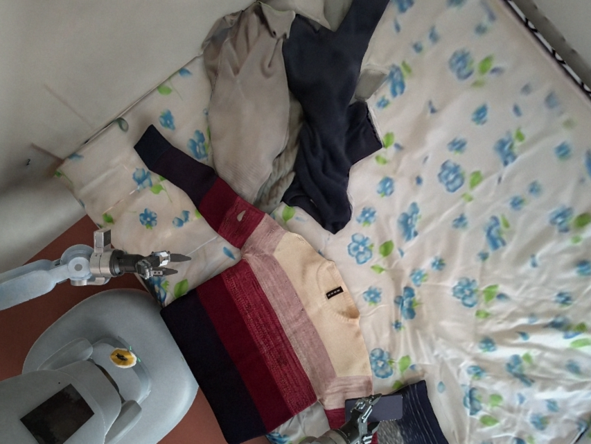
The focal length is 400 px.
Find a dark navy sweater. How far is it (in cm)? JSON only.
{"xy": [355, 136], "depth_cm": 126.6}
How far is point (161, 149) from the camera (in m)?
1.197
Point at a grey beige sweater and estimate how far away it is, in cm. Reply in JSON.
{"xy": [287, 161], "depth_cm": 121.8}
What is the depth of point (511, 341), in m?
1.266
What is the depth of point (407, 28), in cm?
132.2
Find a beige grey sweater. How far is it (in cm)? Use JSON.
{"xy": [247, 114], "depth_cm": 121.2}
